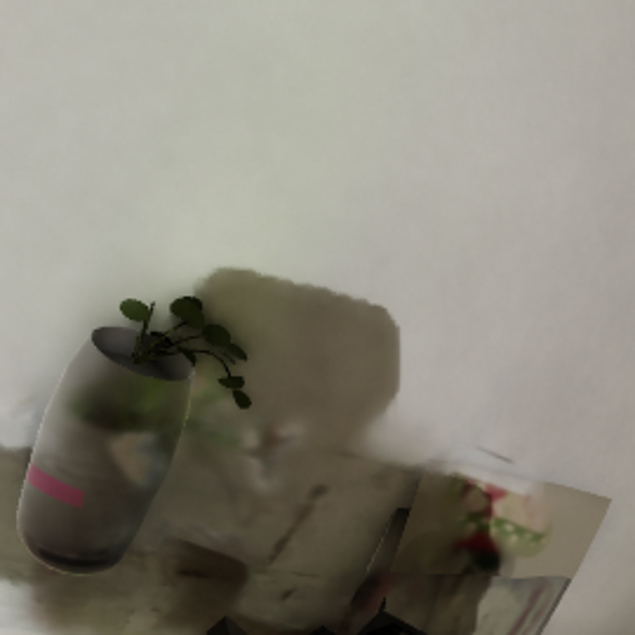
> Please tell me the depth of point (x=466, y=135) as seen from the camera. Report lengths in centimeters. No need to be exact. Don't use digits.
forty-seven centimetres
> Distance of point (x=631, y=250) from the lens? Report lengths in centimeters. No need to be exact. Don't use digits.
sixty centimetres
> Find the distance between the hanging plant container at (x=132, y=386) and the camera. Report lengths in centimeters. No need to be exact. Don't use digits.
thirty-one centimetres
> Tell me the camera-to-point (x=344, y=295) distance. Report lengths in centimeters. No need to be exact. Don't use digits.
forty-six centimetres
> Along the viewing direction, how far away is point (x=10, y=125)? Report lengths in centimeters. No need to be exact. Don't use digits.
thirty-two centimetres
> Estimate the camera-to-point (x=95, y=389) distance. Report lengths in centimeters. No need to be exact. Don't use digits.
thirty-one centimetres
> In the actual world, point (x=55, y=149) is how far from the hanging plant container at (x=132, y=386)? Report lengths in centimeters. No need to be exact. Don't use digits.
nineteen centimetres
